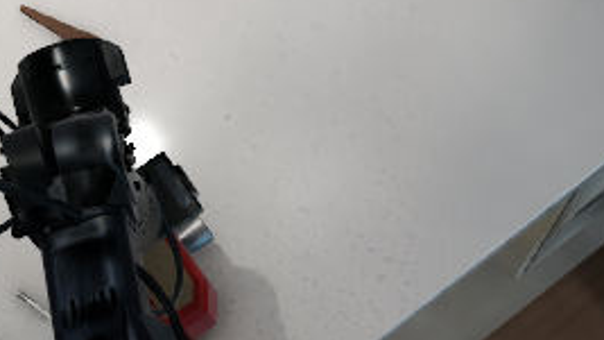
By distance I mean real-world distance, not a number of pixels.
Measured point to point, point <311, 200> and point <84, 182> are 433 millimetres apart.
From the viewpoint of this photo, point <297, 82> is 1185 millimetres away.
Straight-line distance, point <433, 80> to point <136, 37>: 265 millimetres.
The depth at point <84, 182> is 747 millimetres.
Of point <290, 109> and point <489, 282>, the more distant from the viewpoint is point <489, 282>.
